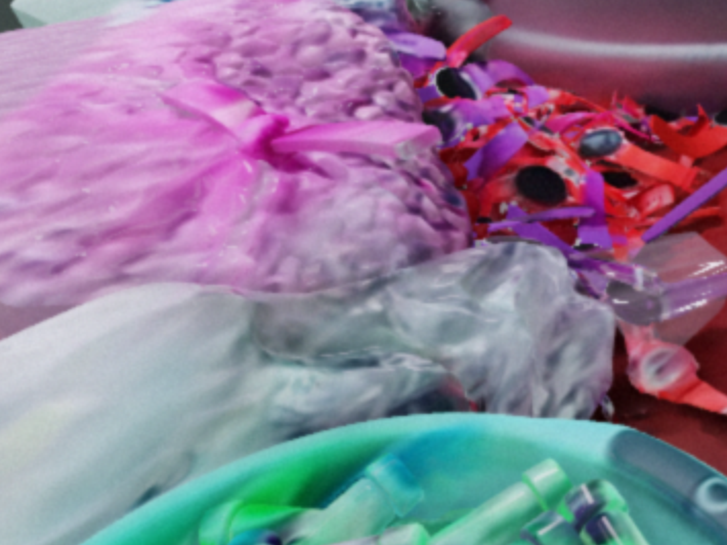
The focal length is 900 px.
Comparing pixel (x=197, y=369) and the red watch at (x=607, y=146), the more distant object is the red watch at (x=607, y=146).
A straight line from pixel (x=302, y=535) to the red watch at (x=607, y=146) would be 39.0 centimetres long.
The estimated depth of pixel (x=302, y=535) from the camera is 32.1 centimetres.
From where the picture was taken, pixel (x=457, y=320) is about 40.9 centimetres away.
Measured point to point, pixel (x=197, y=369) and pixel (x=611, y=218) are 28.6 centimetres apart.
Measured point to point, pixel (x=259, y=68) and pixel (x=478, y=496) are 30.1 centimetres apart.
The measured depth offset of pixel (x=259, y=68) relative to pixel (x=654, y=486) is 26.3 centimetres.
